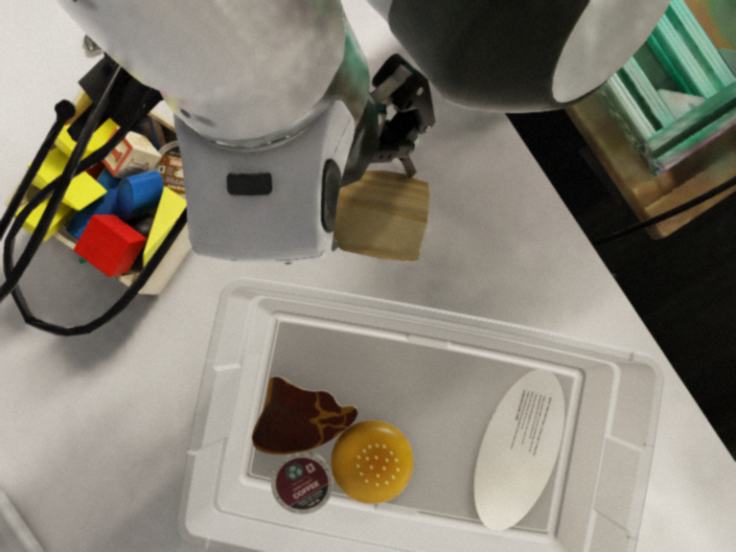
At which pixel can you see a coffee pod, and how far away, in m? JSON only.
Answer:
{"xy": [308, 487], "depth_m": 0.617}

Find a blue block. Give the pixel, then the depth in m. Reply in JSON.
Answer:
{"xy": [145, 187], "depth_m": 0.604}

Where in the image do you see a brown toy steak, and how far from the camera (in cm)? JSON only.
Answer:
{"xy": [281, 419], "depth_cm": 65.2}

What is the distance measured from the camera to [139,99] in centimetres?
38.5

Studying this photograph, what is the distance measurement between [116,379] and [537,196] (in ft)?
1.33

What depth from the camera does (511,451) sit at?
660mm

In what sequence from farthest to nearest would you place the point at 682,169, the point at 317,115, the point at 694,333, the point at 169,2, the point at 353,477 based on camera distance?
the point at 694,333
the point at 682,169
the point at 353,477
the point at 317,115
the point at 169,2

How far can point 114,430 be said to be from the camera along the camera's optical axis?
67.0 centimetres

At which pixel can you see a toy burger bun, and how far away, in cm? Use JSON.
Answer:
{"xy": [387, 468], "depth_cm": 64.6}

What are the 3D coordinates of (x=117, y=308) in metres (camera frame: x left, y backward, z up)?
(0.128, -0.389, -0.016)

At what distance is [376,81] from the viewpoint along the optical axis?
448 millimetres

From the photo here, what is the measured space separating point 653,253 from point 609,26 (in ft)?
5.30

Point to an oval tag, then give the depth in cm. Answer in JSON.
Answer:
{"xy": [530, 410], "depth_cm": 66.1}

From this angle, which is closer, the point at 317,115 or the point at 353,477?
the point at 317,115

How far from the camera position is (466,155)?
2.216 feet

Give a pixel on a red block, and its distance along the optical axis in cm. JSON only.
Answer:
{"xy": [102, 235], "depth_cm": 59.4}

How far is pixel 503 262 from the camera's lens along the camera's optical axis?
67.2cm

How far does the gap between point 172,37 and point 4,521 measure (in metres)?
0.56

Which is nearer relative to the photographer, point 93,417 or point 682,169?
point 93,417

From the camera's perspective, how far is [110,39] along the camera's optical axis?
0.25 m

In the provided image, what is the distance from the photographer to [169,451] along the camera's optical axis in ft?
2.19

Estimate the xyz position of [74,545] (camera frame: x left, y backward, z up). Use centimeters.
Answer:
(25.7, -66.7, -23.6)

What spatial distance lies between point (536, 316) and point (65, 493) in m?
0.44
